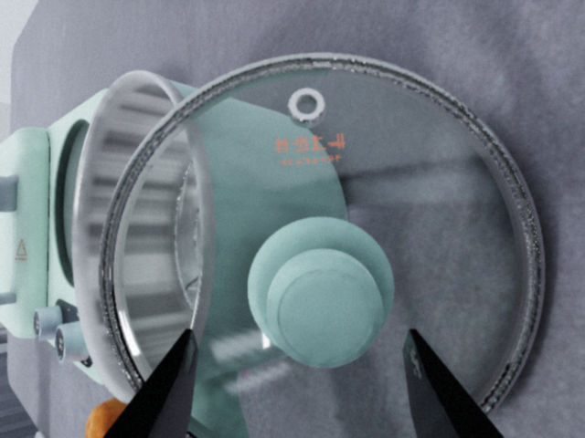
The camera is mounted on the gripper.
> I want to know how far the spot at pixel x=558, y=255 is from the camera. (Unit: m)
About 0.148 meters.
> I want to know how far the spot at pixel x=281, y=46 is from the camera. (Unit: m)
About 0.261 meters.
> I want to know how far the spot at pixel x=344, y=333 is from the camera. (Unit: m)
About 0.108 meters.
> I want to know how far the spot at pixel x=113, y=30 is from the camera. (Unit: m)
About 0.480 meters.
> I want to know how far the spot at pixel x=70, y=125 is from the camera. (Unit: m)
About 0.401 meters.
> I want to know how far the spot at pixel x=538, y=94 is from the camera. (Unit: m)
About 0.153 meters.
